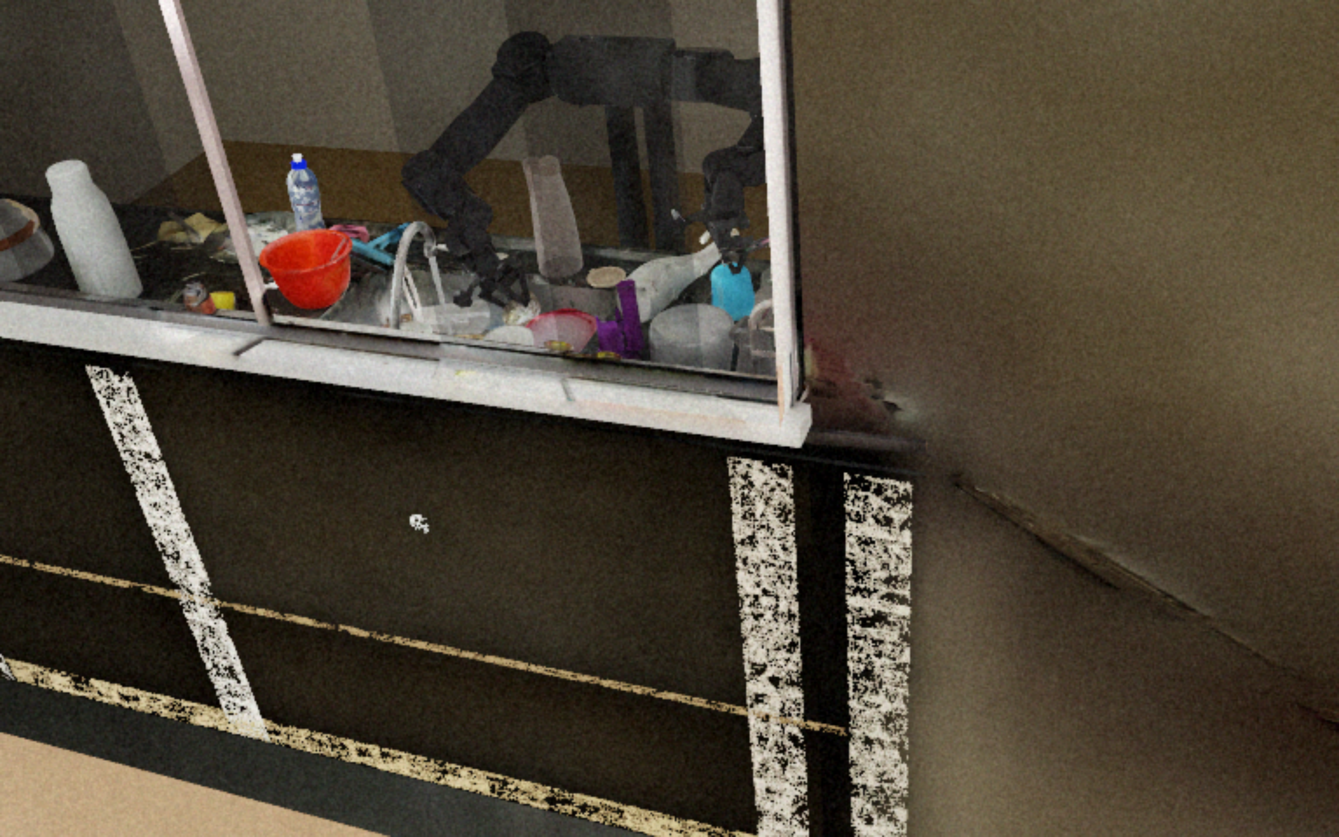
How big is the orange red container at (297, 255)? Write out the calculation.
Real size ~ 15.6 cm
Opposite edges: (268, 269), (350, 269)
Size in the image = 350 - 268 = 82 px
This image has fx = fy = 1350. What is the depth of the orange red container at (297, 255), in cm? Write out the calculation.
Distance from the camera = focal length * real size / size in the image = 1350 * 15.6 / 82 = 256.8 cm
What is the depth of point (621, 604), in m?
2.50
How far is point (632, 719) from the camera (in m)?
2.68
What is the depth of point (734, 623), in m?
2.42
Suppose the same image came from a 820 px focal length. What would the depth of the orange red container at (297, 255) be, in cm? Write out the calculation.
Distance from the camera = focal length * real size / size in the image = 820 * 15.6 / 82 = 156.0 cm
